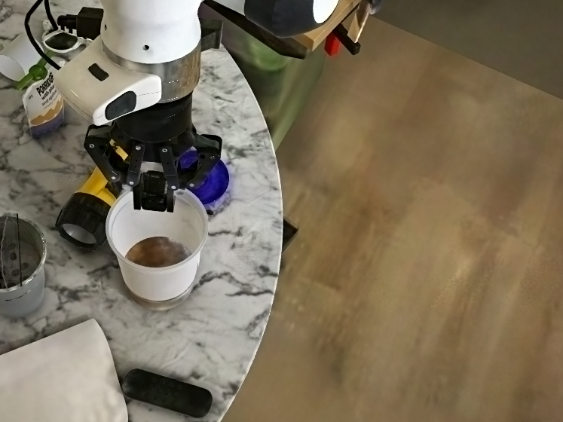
How far does the camera sit from the white paper at (36, 403)? (Unit: centimeters) Just the number. 103
What's the range from the camera to the white food pouch at (41, 99)? (Unit: centimeters) Just the number. 115
What distance separates the cylindrical container at (22, 241) from the camera? (Unit: centimeters) Just the number. 100
What's the depth to the spot at pixel (449, 238)? (Unit: centimeters) Just the number. 204
Need depth of the black oblong slab at (156, 393) from the camera. (Unit: centimeters) Just the number. 104
At what distance from the camera does the spot at pixel (376, 302) appear? (Unit: centimeters) Just the number. 194
